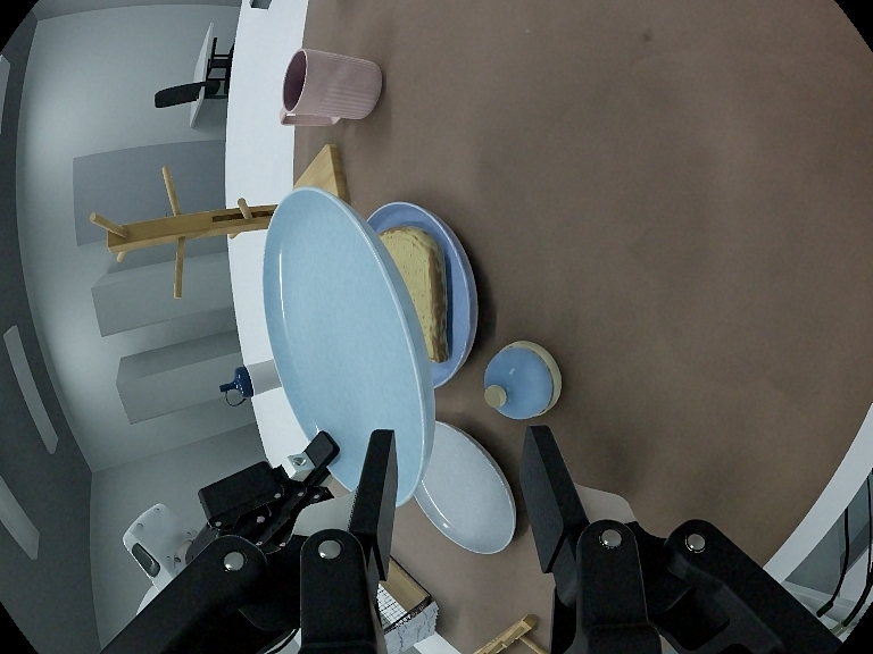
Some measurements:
Out of the small light blue dome and the pale grey plate at (482,493), the one further from the camera is the pale grey plate.
A gripper closing on the small light blue dome needs an opening of about 6 cm.
The scene depth at the wooden mug rack at (242,219) is 42 cm.
Depth-wise, of the wooden plate rack at (521,629) and the light blue plate at (327,261), the nearer is the light blue plate.
